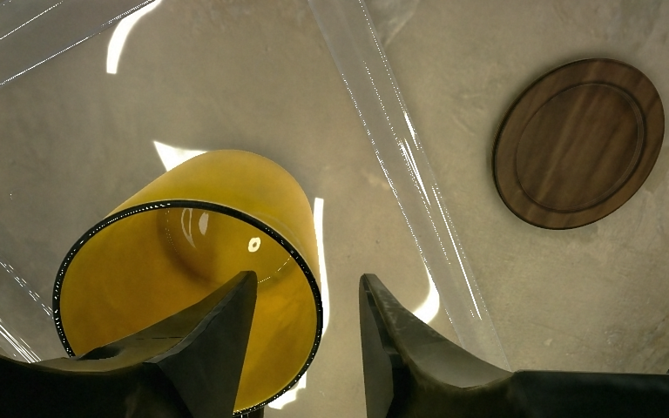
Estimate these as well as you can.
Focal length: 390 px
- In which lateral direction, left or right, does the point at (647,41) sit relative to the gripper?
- right
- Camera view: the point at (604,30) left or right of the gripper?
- right
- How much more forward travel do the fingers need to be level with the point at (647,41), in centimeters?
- 11 centimeters
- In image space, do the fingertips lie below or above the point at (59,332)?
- above
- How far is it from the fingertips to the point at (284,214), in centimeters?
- 2 centimeters
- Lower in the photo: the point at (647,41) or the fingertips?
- the fingertips
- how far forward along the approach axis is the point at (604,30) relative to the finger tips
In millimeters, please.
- 114 millimeters
